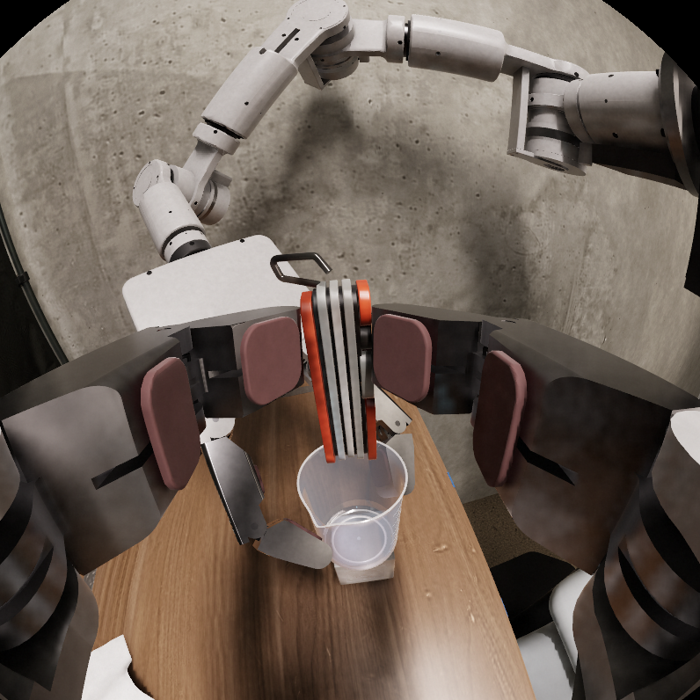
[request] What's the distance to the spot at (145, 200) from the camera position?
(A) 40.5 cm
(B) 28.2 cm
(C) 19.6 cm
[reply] B
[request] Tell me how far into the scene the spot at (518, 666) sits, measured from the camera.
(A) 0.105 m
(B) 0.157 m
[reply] B
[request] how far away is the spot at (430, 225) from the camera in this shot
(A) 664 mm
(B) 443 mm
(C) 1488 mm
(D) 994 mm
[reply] A
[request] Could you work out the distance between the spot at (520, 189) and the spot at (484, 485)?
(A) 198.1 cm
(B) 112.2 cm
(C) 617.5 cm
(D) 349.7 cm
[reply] B
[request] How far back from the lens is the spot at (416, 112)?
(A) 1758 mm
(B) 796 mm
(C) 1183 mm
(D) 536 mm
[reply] D
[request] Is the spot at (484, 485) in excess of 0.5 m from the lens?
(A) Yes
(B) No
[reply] A
